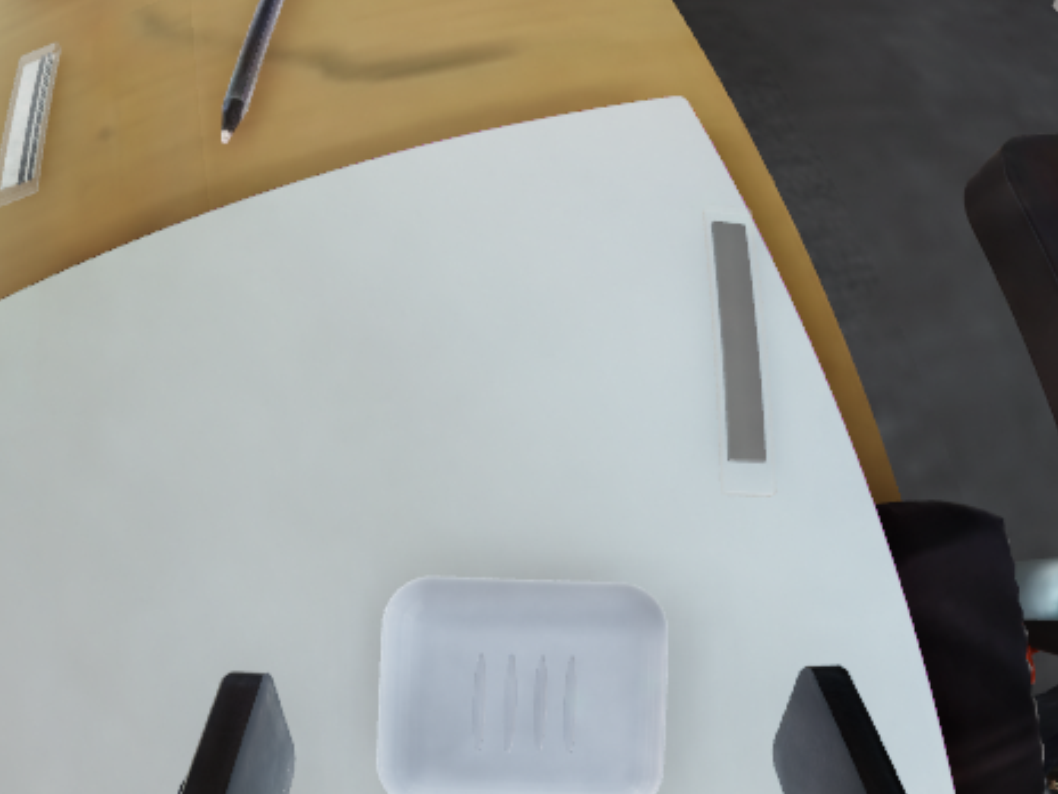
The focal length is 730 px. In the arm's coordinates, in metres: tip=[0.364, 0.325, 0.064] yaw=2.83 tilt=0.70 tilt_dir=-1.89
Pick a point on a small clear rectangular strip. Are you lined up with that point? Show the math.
Small clear rectangular strip: pixel (35, 87)
Where the gripper would land if lowered straight down: (536, 671)
Error right in the picture ≈ -0.159 m
Error up in the picture ≈ 0.175 m
Picture right, in the arm's axes = (cos(yaw), sin(yaw)) = (cos(2.83), sin(2.83)) = (-0.952, 0.307)
Picture up, in the arm's axes = (-sin(yaw), cos(yaw)) = (-0.307, -0.952)
Move = error right × picture right + error up × picture up = -0.159 × (-0.952, 0.307) + 0.175 × (-0.307, -0.952) = (0.098, -0.215) m
Goal = tip + move = (0.364, 0.325) + (0.098, -0.215) = (0.462, 0.110) m
Length of the move = √(0.098² + (-0.215)²) = 0.236 m
Lined up (within 0.02 m)? 0.236 ≥ 0.02, so no
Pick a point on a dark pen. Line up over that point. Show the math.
Dark pen: pixel (251, 62)
Where the gripper would land if lowered straight down: (536, 671)
Error right in the picture ≈ -0.077 m
Error up in the picture ≈ 0.164 m
Picture right, in the arm's axes = (cos(yaw), sin(yaw)) = (cos(2.83), sin(2.83)) = (-0.952, 0.307)
Picture up, in the arm's axes = (-sin(yaw), cos(yaw)) = (-0.307, -0.952)
Move = error right × picture right + error up × picture up = -0.077 × (-0.952, 0.307) + 0.164 × (-0.307, -0.952) = (0.023, -0.180) m
Goal = tip + move = (0.364, 0.325) + (0.023, -0.180) = (0.387, 0.145) m
Length of the move = √(0.023² + (-0.180)²) = 0.181 m
Lined up already (within 0.02 m)? 0.181 ≥ 0.02, so no
